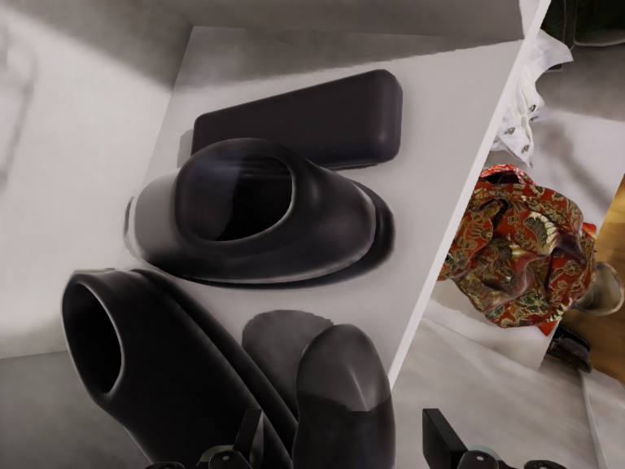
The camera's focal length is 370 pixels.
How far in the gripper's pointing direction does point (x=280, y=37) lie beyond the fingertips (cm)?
10.9 cm

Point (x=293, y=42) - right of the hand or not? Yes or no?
no

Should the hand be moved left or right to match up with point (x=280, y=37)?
left

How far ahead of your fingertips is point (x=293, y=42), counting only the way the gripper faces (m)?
0.101 m

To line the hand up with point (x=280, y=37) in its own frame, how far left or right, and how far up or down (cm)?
left by 4.0 cm, up by 24.9 cm

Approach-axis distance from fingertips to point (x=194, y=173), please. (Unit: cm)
3.2 cm

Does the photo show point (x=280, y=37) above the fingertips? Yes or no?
yes

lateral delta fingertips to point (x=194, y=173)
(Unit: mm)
left by 83 mm

